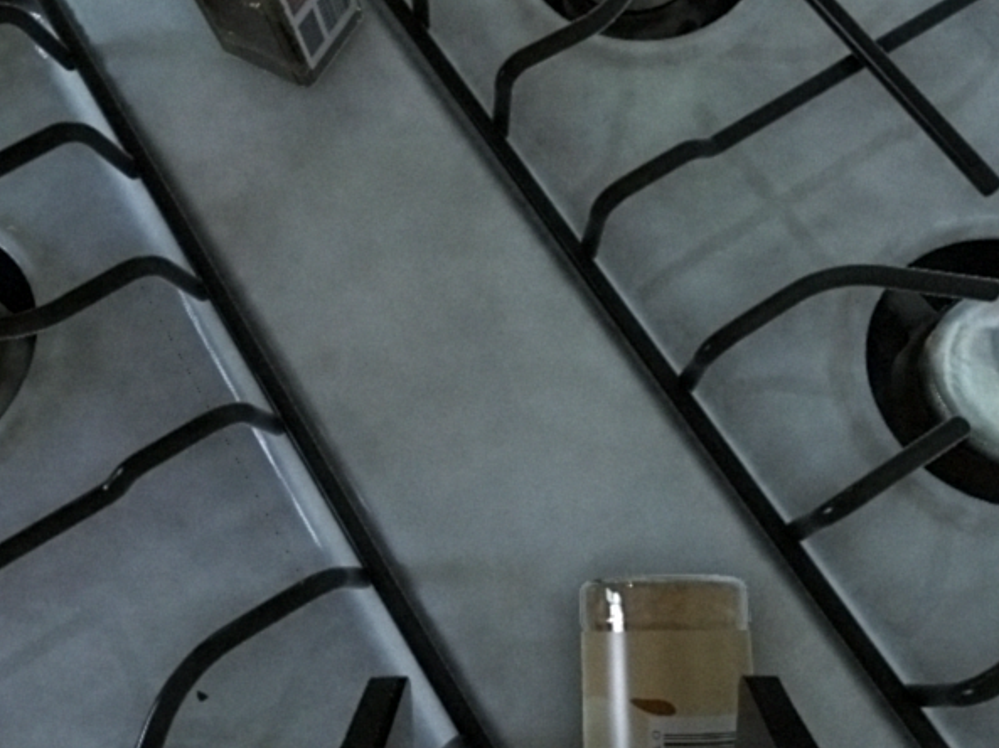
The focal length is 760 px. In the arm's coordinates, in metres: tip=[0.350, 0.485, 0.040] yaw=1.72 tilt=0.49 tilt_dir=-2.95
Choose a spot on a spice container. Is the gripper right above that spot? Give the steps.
Spice container: pixel (671, 651)
Going straight down, the gripper lands at: (568, 681)
Offset right in the image ≈ 0.024 m
Offset up in the image ≈ 0.010 m
Image right, in the arm's axes = (cos(yaw), sin(yaw)) = (cos(1.72), sin(1.72)) = (-0.149, 0.989)
Image up, in the arm's axes = (-sin(yaw), cos(yaw)) = (-0.989, -0.149)
Move = offset right * image right + offset up * image up = 0.024 * (-0.149, 0.989) + 0.010 * (-0.989, -0.149) = (-0.013, 0.022) m
New position = tip + move = (0.350, 0.485) + (-0.013, 0.022) = (0.337, 0.507) m
Distance to move = sqrt((-0.013)^2 + 0.022^2) = 0.026 m
Lined up (within 0.02 m)? 0.026 >= 0.02, so no
